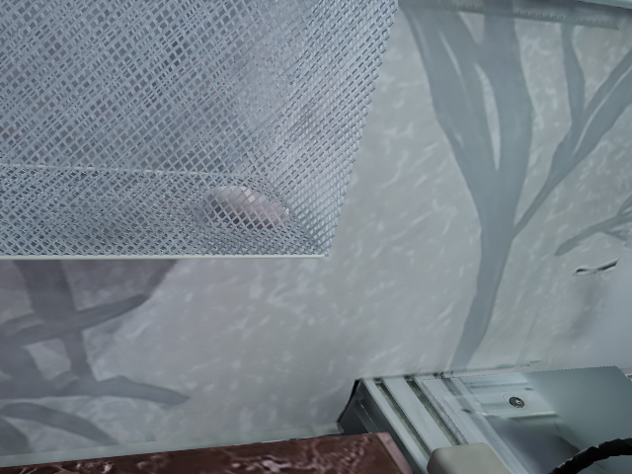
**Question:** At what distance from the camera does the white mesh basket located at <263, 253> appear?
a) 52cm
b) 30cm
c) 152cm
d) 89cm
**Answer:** a

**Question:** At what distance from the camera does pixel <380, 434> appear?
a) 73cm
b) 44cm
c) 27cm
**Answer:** a

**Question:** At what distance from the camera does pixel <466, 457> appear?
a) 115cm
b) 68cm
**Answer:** b

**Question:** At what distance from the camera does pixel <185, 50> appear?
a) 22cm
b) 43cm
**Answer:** b

